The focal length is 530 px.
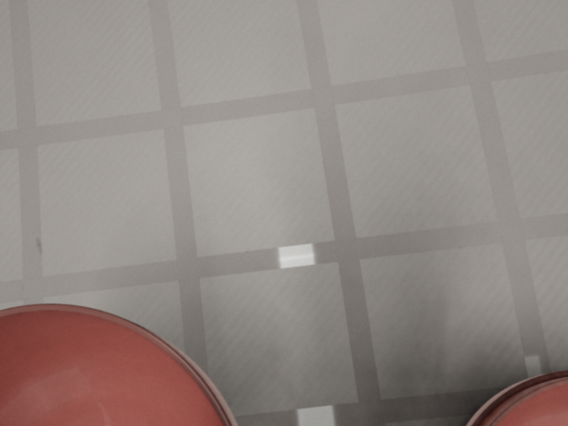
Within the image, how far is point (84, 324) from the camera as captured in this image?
0.167 metres

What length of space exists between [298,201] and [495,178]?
4.32 inches

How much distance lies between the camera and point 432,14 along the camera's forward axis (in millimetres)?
312

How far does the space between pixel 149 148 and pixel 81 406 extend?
0.536ft

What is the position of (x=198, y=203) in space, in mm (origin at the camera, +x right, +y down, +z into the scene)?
(-49, -5, 307)

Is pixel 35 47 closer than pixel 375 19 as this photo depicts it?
No

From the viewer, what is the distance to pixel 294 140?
12.11 inches

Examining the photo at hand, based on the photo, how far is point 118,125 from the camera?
0.321 m

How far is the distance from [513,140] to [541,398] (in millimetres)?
138

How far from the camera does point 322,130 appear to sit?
1.006 feet

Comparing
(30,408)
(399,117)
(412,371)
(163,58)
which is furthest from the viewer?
(163,58)

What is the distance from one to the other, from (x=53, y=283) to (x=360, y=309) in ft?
0.574

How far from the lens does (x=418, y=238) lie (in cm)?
28.9

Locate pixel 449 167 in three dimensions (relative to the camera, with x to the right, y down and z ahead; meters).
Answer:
(0.092, -0.026, 0.295)

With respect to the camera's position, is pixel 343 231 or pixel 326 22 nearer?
pixel 343 231

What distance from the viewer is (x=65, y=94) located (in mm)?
329

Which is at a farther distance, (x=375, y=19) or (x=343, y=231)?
(x=375, y=19)

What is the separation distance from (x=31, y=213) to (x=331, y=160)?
179 millimetres

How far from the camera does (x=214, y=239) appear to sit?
302 mm

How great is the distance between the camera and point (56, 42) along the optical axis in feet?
1.103

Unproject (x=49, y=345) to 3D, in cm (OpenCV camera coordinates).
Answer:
(-7.8, 4.4, 17.8)

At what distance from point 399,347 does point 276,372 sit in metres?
0.067

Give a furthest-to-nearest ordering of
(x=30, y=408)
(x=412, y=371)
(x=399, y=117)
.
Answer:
(x=399, y=117)
(x=412, y=371)
(x=30, y=408)
